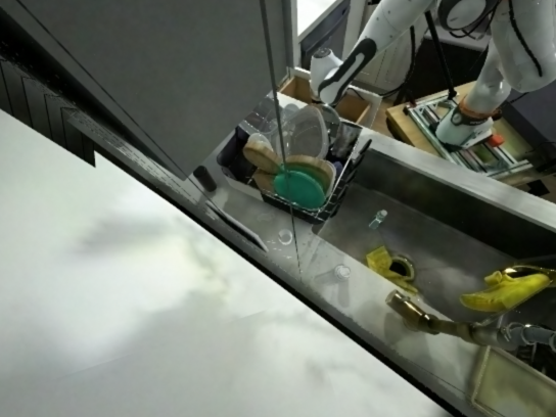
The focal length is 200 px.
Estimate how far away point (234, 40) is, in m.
0.28
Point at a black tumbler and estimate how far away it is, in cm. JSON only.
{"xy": [206, 180], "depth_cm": 66.8}
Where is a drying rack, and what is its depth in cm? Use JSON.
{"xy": [330, 205], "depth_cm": 67.1}
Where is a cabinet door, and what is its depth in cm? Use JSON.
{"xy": [289, 32], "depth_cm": 35.3}
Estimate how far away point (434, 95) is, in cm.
107.3
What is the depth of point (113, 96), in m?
0.20
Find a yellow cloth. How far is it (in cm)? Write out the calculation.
Position in the image: (514, 289)
Endpoints: (494, 273), (514, 305)
Span in pixels = √((514 − 494)² + (305 − 273)²) = 38 px
Real span ≈ 7.1 cm
Depth = focal length × real span ÷ span in pixels = 200 × 7.1 ÷ 38 = 37.4 cm
